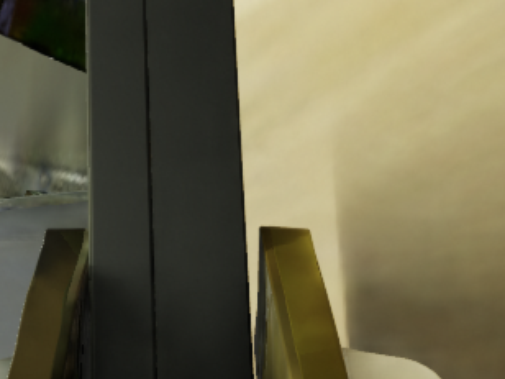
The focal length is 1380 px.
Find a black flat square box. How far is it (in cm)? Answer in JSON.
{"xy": [187, 304], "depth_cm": 17.6}
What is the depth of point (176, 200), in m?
0.181
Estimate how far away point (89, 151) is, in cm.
18.2
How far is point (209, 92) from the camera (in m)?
0.186
